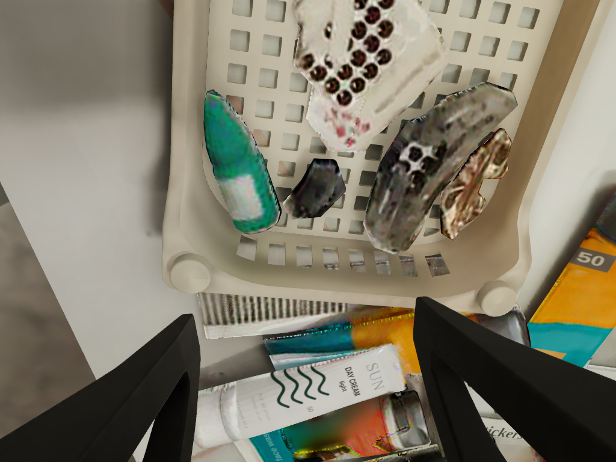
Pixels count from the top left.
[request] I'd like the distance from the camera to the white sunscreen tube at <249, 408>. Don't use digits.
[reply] twenty-seven centimetres
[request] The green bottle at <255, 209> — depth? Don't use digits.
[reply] twenty-two centimetres
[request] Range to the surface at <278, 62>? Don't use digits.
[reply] twenty-one centimetres
